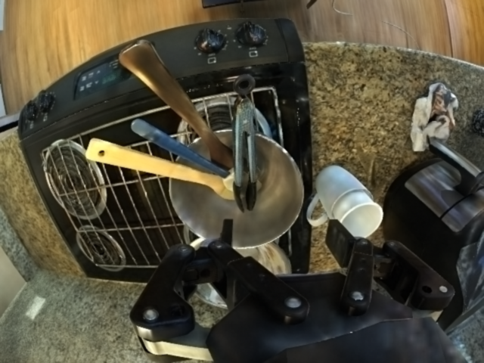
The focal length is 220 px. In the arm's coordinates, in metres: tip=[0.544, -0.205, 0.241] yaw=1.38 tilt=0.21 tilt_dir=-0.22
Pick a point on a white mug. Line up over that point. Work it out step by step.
White mug: pixel (326, 189)
Spot straight below the gripper: (260, 143)
Offset right in the image ≈ 0.129 m
Offset up in the image ≈ -0.075 m
Image right, in the arm's axes = (cos(yaw), sin(yaw)) = (cos(1.38), sin(1.38)) = (0.190, 0.982)
Image up, in the arm's axes = (-sin(yaw), cos(yaw)) = (-0.982, 0.190)
Move = offset right * image right + offset up * image up = 0.129 * (0.190, 0.982) + (-0.075) * (-0.982, 0.190) = (0.098, 0.112) m
New position = tip + move = (0.544, -0.205) + (0.098, 0.112) = (0.642, -0.093) m
Length of the move = sqrt(0.098^2 + 0.112^2) = 0.149 m
Lined up already (within 0.02 m)? 0.149 >= 0.02, so no
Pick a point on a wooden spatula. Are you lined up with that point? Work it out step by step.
Wooden spatula: pixel (172, 95)
Spot straight below the gripper: (260, 143)
Offset right in the image ≈ -0.096 m
Offset up in the image ≈ 0.093 m
Image right, in the arm's axes = (cos(yaw), sin(yaw)) = (cos(1.38), sin(1.38)) = (0.190, 0.982)
Image up, in the arm's axes = (-sin(yaw), cos(yaw)) = (-0.982, 0.190)
Move = offset right * image right + offset up * image up = -0.096 * (0.190, 0.982) + 0.093 * (-0.982, 0.190) = (-0.110, -0.077) m
New position = tip + move = (0.544, -0.205) + (-0.110, -0.077) = (0.434, -0.282) m
Length of the move = sqrt((-0.110)^2 + (-0.077)^2) = 0.134 m
Lined up (within 0.02 m)? 0.134 >= 0.02, so no
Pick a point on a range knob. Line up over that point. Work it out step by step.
Range knob: pixel (207, 39)
Spot straight below the gripper: (260, 143)
Offset right in the image ≈ -0.100 m
Offset up in the image ≈ 0.187 m
Image right, in the arm's axes = (cos(yaw), sin(yaw)) = (cos(1.38), sin(1.38)) = (0.190, 0.982)
Image up, in the arm's axes = (-sin(yaw), cos(yaw)) = (-0.982, 0.190)
Move = offset right * image right + offset up * image up = -0.100 * (0.190, 0.982) + 0.187 * (-0.982, 0.190) = (-0.203, -0.063) m
New position = tip + move = (0.544, -0.205) + (-0.203, -0.063) = (0.341, -0.268) m
Length of the move = sqrt((-0.203)^2 + (-0.063)^2) = 0.213 m
Lined up already (within 0.02 m)? 0.213 >= 0.02, so no
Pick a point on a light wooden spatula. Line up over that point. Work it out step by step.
Light wooden spatula: pixel (110, 153)
Spot straight below the gripper: (260, 143)
Offset right in the image ≈ -0.183 m
Offset up in the image ≈ 0.034 m, after correcting for the viewing angle (in raw pixels, the point is below the landing spot)
Image right, in the arm's axes = (cos(yaw), sin(yaw)) = (cos(1.38), sin(1.38)) = (0.190, 0.982)
Image up, in the arm's axes = (-sin(yaw), cos(yaw)) = (-0.982, 0.190)
Move = offset right * image right + offset up * image up = -0.183 * (0.190, 0.982) + 0.034 * (-0.982, 0.190) = (-0.068, -0.173) m
New position = tip + move = (0.544, -0.205) + (-0.068, -0.173) = (0.476, -0.378) m
Length of the move = sqrt((-0.068)^2 + (-0.173)^2) = 0.186 m
Lined up already (within 0.02 m)? 0.186 >= 0.02, so no
